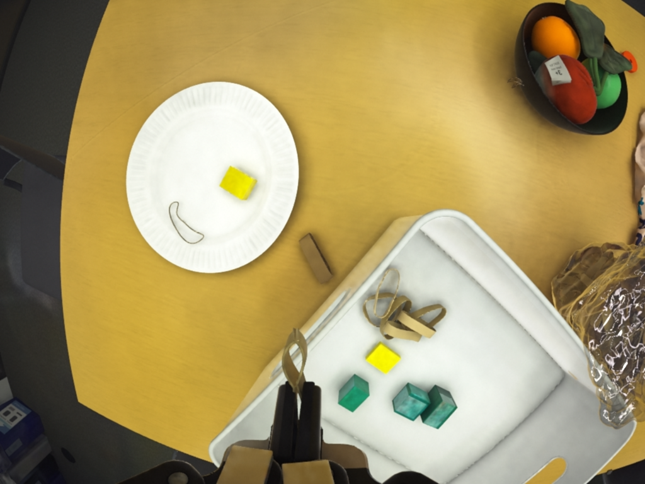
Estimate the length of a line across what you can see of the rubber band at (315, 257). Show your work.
True size: about 5.5 cm
Edge pixels: (304, 236), (327, 280)
Size in the image = sqrt((327 - 304)^2 + (280 - 236)^2) = 50 px
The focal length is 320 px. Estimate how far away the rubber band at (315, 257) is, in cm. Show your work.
Depth = focal length * true size / size in the image = 320 * 5.5 / 50 = 35.2 cm
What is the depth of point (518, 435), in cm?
34.1
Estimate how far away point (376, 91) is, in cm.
32.7
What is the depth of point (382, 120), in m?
0.330
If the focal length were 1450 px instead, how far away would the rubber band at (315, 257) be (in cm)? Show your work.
Depth = focal length * true size / size in the image = 1450 * 5.5 / 50 = 159.5 cm
